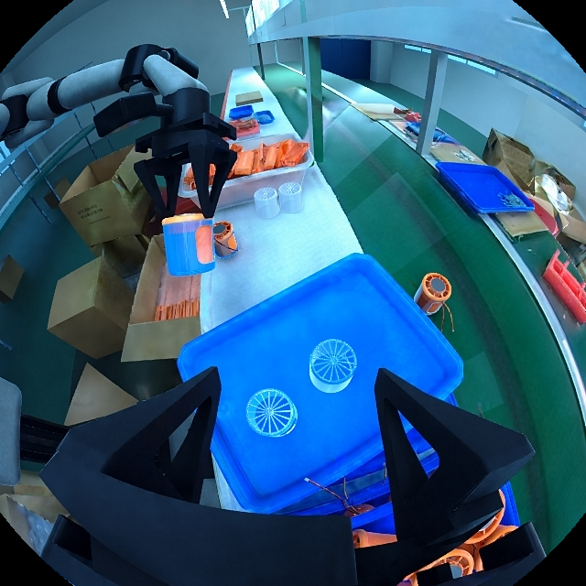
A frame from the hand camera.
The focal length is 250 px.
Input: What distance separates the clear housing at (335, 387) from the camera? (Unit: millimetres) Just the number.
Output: 277
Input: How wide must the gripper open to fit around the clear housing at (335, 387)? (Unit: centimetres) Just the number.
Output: 5.3
